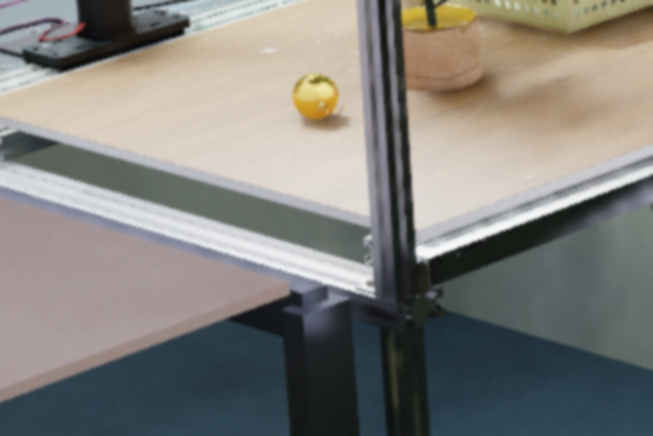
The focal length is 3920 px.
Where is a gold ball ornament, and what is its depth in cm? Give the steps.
Pixel: (311, 85)
Opposite edges: (291, 95), (338, 95)
Apparent size = 338 - 291 = 47 px
Real size ≈ 4.9 cm
Distance from the camera = focal length × real size / apparent size = 3920 × 4.9 / 47 = 408.7 cm
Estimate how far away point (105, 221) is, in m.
3.868
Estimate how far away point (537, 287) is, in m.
5.563
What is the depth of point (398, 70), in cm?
360.9
